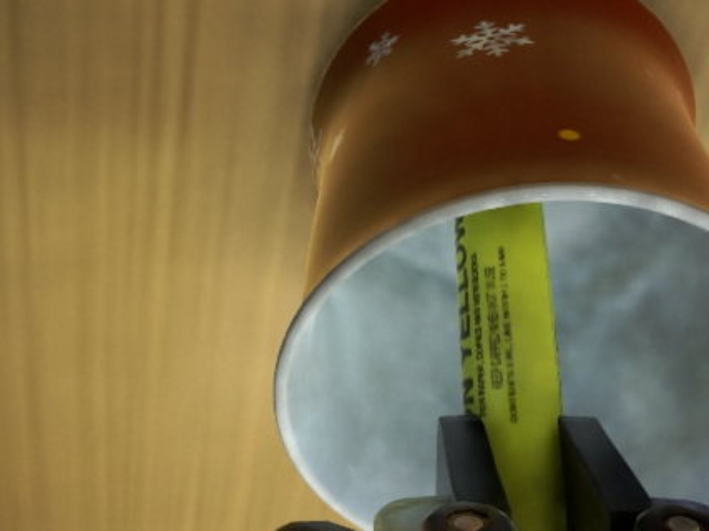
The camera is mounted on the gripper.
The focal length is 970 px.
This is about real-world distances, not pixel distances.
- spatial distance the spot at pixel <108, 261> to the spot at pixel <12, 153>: 39mm.
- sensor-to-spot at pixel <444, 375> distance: 229mm.
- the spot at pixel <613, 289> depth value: 236mm.
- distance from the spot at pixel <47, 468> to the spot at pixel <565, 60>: 229mm.
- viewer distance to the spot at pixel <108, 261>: 270mm.
